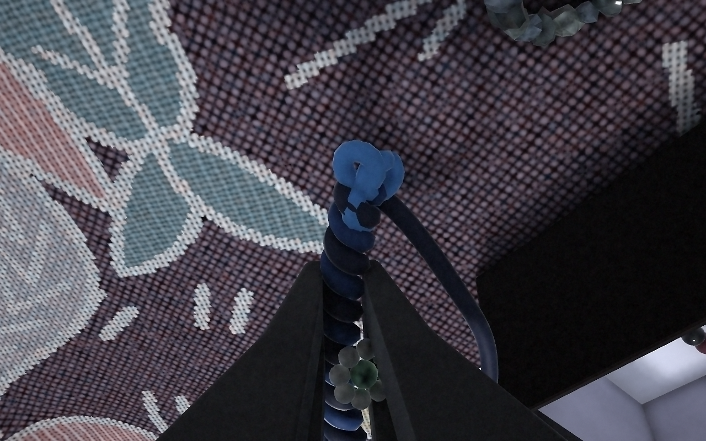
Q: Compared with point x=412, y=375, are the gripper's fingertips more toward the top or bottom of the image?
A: Top
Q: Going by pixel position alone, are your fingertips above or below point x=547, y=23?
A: Below
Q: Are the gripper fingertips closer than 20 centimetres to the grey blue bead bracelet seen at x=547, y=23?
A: Yes
